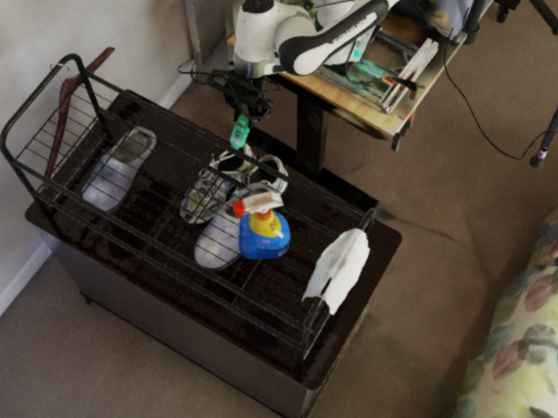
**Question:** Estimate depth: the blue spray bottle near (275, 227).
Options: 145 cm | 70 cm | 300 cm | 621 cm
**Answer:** 145 cm

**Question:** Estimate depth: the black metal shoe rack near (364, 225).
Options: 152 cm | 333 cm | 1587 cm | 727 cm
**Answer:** 152 cm

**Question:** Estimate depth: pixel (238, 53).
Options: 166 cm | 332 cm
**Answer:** 166 cm

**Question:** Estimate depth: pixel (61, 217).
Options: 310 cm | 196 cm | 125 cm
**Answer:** 196 cm

